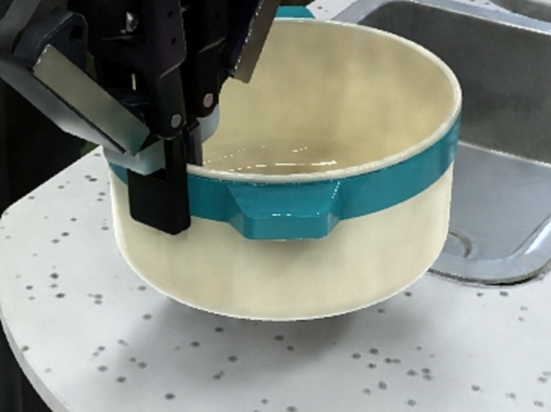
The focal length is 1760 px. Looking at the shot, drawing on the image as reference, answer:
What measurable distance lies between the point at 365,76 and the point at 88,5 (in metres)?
0.176

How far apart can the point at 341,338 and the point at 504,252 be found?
209mm

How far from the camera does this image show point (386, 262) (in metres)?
0.584

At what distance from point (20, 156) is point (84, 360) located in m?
0.460

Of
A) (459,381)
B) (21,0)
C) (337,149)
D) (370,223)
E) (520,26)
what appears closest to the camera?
(21,0)

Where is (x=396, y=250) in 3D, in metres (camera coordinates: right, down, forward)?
(0.040, 0.015, 0.585)

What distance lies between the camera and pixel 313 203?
1.790ft

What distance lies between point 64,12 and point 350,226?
5.02 inches

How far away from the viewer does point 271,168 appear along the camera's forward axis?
0.676 meters

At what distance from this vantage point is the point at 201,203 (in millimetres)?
564

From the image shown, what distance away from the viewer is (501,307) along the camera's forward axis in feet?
2.196

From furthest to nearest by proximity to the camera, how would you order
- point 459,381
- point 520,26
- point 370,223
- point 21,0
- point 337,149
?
1. point 520,26
2. point 337,149
3. point 459,381
4. point 370,223
5. point 21,0

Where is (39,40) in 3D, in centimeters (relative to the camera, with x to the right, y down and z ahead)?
(-6.5, -4.6, 48.6)

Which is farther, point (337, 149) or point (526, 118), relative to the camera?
point (526, 118)

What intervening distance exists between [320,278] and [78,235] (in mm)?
163

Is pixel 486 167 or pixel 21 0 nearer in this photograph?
pixel 21 0

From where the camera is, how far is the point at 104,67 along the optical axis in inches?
21.40

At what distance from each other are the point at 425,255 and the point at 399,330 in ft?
0.202

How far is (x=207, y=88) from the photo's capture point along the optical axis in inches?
21.71

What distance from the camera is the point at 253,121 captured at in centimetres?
67.6

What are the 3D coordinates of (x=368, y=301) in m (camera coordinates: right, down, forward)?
(0.031, 0.032, 0.588)

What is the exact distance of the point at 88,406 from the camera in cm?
60.5

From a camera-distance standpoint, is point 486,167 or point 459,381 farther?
point 486,167
